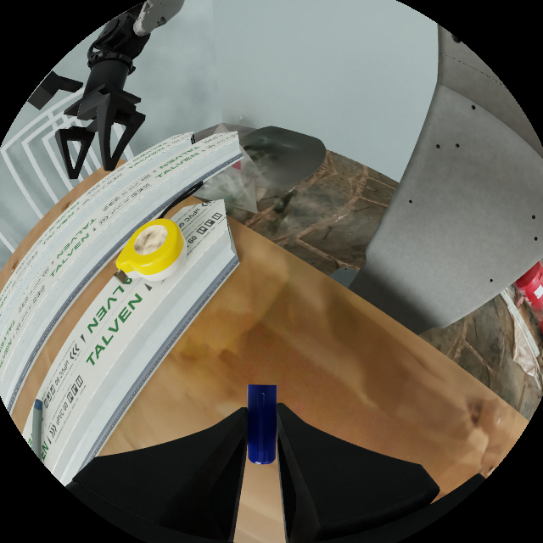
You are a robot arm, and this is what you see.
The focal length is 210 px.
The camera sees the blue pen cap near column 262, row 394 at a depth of 81mm.
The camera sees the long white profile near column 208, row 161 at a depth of 335mm.
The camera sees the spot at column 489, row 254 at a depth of 128mm.
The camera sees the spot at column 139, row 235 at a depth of 175mm.
